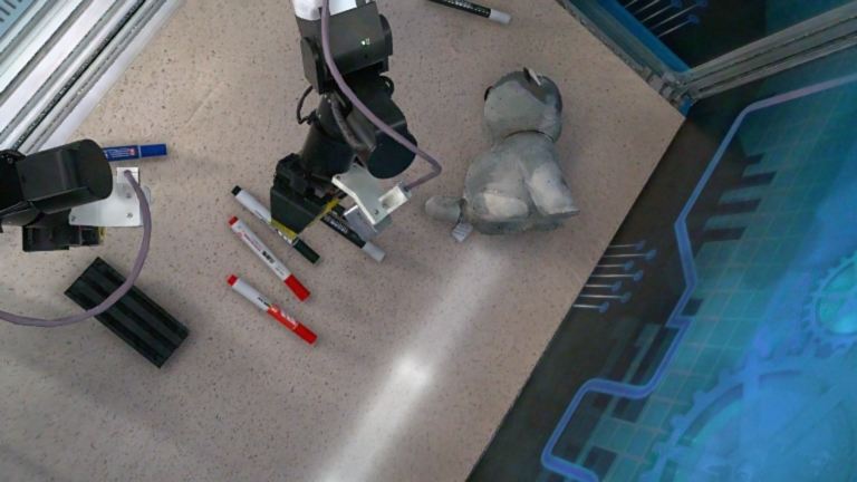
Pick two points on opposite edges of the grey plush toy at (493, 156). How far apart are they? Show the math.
Physical size ≈ 21.5 cm
Endpoints: (484, 94), (506, 234)
Apparent size = √((506 - 484)² + (234 - 94)²) = 142 px
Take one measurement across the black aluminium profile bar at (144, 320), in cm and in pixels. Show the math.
Physical size ≈ 6.0 cm
Endpoints: (126, 343), (158, 304)
Apparent size = √((158 - 126)² + (343 - 304)²) = 50 px
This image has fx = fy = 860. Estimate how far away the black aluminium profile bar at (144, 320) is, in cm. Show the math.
Distance from the camera = focal length · physical size / apparent size = 860 · 6.0 / 50 = 103.2 cm
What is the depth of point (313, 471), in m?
1.15
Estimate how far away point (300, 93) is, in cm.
117.3
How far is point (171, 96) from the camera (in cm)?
111.5
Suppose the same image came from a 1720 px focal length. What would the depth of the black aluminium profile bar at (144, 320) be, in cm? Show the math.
Distance from the camera = focal length · physical size / apparent size = 1720 · 6.0 / 50 = 206.4 cm
